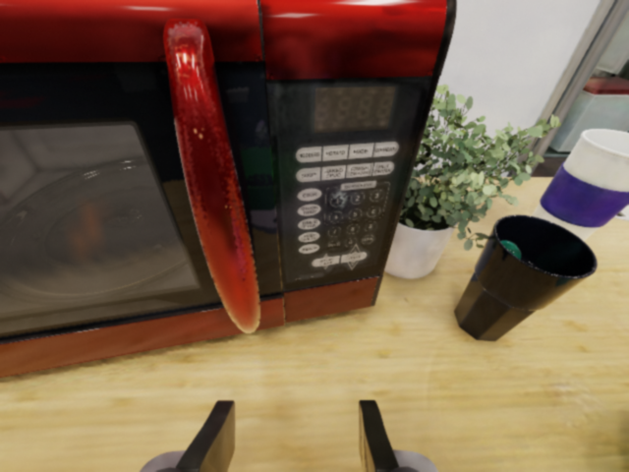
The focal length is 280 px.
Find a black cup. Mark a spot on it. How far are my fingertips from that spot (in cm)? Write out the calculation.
Where the fingertips would meet: pixel (298, 420), depth ≈ 11.9 cm
Black cup: pixel (553, 249), depth ≈ 26.3 cm
Ahead = object depth - fingertip depth = 26.3 - 11.9 = 14.4 cm
Right of the fingertips ≈ 23.6 cm
Down from the fingertips ≈ -6.7 cm
Distance = sqrt(ahead^2 + right^2 + down^2) = sqrt(14.4^2 + 23.6^2 + (-6.7)^2) = 28.4 cm
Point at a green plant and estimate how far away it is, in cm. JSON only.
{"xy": [424, 250], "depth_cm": 32.8}
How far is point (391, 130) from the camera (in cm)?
17.6
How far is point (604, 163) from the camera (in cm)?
31.7
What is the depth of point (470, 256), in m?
0.405
